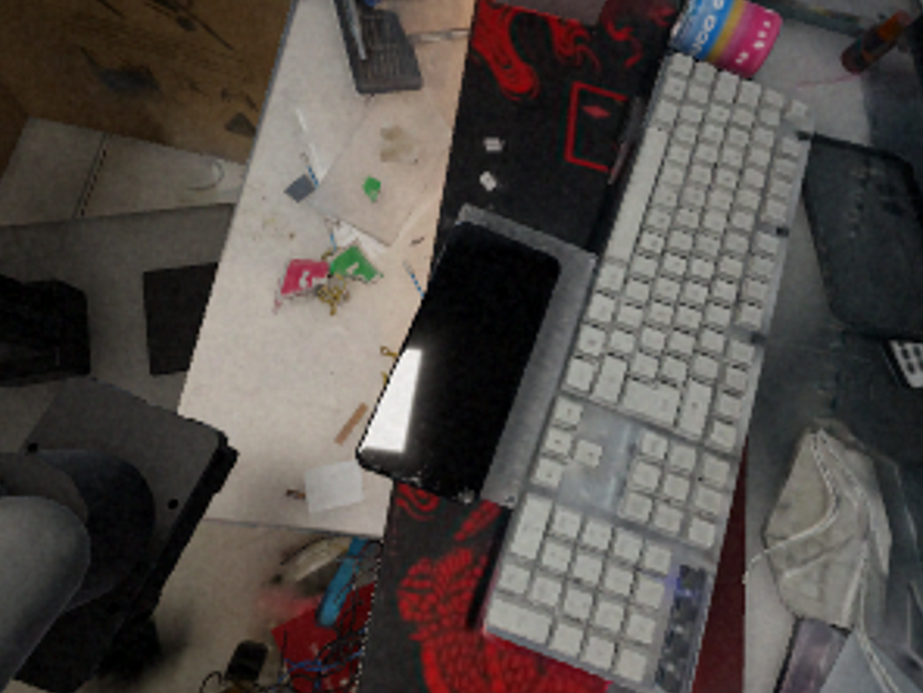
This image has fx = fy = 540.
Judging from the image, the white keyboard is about 42 centimeters long.
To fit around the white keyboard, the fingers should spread 13 centimeters.
